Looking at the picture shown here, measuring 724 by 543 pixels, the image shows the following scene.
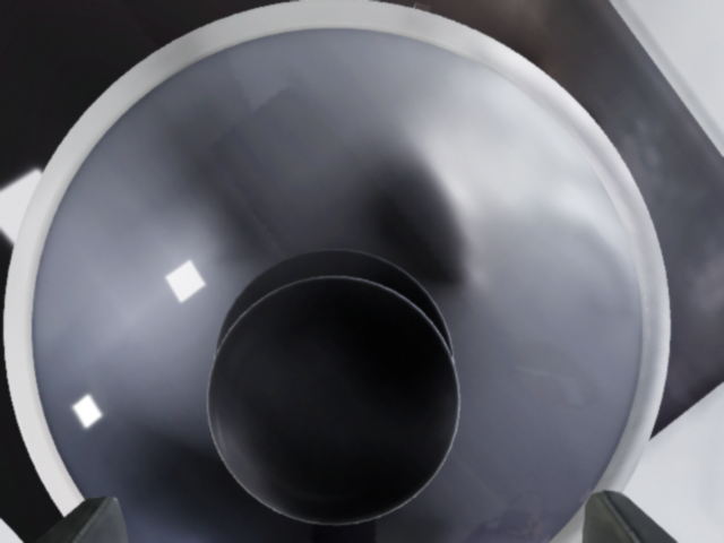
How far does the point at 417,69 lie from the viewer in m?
0.158

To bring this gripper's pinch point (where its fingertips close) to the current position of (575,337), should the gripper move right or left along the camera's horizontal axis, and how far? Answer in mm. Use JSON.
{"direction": "right", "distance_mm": 62}

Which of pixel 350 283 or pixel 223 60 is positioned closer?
pixel 350 283

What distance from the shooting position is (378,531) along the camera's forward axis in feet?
0.537

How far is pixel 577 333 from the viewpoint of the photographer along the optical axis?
0.536ft

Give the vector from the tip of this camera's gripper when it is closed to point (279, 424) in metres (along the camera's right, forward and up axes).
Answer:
(-0.016, 0.023, 0.010)

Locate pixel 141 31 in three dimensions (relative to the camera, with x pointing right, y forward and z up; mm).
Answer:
(-112, 292, 122)

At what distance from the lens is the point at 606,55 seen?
299mm

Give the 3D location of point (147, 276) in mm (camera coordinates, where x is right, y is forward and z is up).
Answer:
(-58, 156, -1)

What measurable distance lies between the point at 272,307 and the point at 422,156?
62mm

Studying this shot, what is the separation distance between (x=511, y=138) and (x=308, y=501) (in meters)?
0.108

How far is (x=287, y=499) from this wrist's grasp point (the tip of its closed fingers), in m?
0.029

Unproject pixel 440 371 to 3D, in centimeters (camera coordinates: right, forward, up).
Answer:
(1.7, 12.2, -2.1)

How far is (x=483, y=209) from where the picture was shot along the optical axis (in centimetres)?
15.7

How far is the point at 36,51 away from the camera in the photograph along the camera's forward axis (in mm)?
292

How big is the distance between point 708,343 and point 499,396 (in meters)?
0.218

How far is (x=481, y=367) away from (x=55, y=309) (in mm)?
121

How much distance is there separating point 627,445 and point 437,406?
83 mm

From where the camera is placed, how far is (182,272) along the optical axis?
15.4 centimetres

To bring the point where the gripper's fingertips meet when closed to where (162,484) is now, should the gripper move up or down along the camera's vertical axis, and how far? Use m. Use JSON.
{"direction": "down", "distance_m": 0.019}

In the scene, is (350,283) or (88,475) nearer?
(350,283)

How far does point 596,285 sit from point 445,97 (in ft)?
0.225

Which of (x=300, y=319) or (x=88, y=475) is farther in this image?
(x=88, y=475)

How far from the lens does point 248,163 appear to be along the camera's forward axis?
0.153 meters

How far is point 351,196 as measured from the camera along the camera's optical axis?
153 mm
